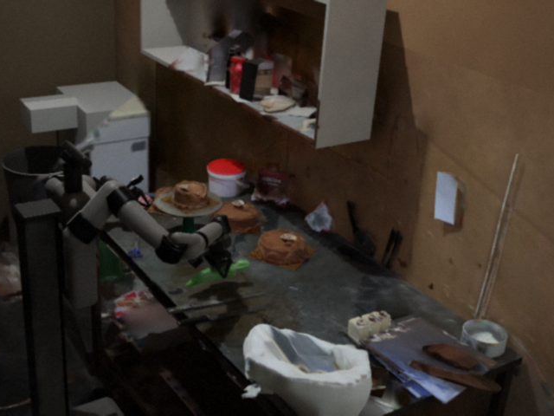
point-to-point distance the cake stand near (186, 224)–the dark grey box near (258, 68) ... 0.70 m
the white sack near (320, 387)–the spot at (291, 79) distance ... 1.55 m
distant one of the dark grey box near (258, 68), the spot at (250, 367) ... the dark grey box near (258, 68)
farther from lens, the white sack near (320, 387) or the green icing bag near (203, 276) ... the green icing bag
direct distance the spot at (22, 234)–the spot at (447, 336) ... 1.43 m
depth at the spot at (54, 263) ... 2.54 m
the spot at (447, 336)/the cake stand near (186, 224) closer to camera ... the spot at (447, 336)
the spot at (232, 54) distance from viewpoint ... 3.30 m
